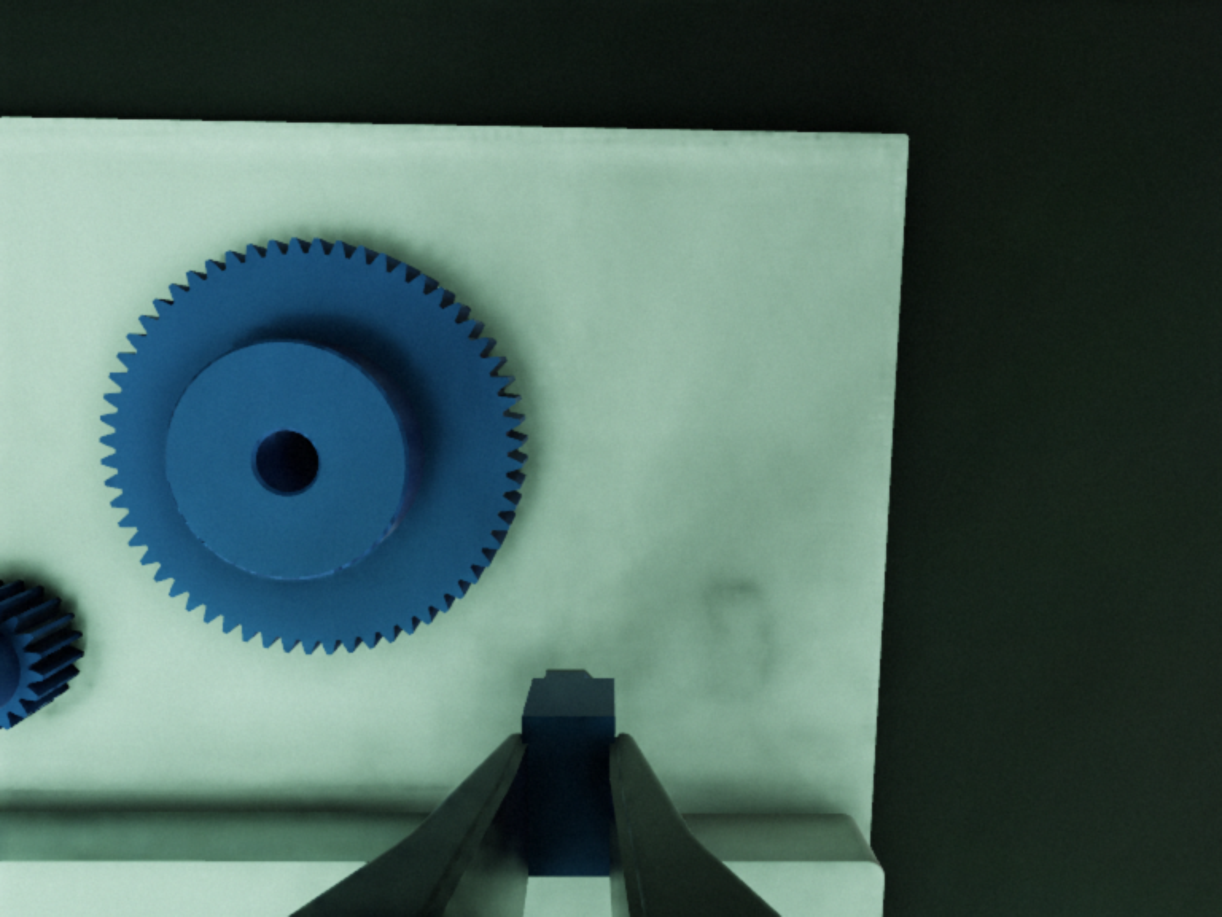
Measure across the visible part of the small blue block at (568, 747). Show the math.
Physical size ~ 3.0 cm
Edges: (568, 668), (568, 877)
Apparent size = 877 - 668 = 209 px
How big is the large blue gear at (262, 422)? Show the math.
Physical size ~ 6.2 cm
Edges: (122, 352), (502, 541)
Apparent size = sqrt((502 - 122)**2 + (541 - 352)**2) = 424 px
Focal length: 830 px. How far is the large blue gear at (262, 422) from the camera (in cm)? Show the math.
Depth = focal length * physical size / apparent size = 830 * 6.2 / 424 = 12.1 cm
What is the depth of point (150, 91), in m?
0.13
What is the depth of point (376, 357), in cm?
12.2
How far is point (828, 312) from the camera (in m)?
0.13
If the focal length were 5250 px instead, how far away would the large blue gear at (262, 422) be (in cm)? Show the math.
Depth = focal length * physical size / apparent size = 5250 * 6.2 / 424 = 76.8 cm
